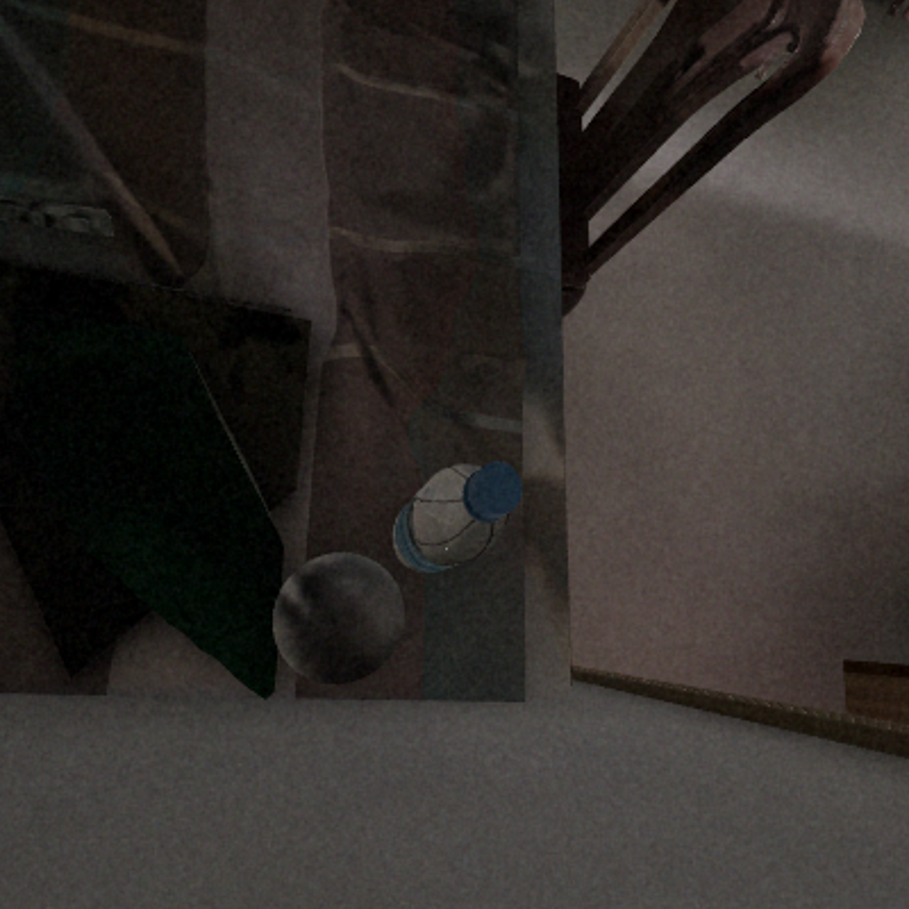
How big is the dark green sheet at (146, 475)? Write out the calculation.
Actual span ≈ 34.6 cm
Edge pixels: (62, 316), (264, 699)
Span in the image = √((264 − 62)² + (699 − 316)²) = 433 px
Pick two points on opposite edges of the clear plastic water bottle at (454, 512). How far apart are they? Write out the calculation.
Actual span ≈ 6.3 cm
Edge pixels: (426, 484), (490, 548)
Span in the image = √((490 − 426)² + (548 − 484)²) = 91 px
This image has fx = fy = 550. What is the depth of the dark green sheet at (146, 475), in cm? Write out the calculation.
Distance = focal length × actual span ÷ span in the image = 550 × 34.6 ÷ 433 = 43.9 cm
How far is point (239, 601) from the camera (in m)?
0.41
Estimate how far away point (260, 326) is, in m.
0.50
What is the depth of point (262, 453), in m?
0.48
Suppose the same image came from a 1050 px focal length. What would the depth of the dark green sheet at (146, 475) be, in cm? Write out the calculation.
Distance = focal length × actual span ÷ span in the image = 1050 × 34.6 ÷ 433 = 83.9 cm
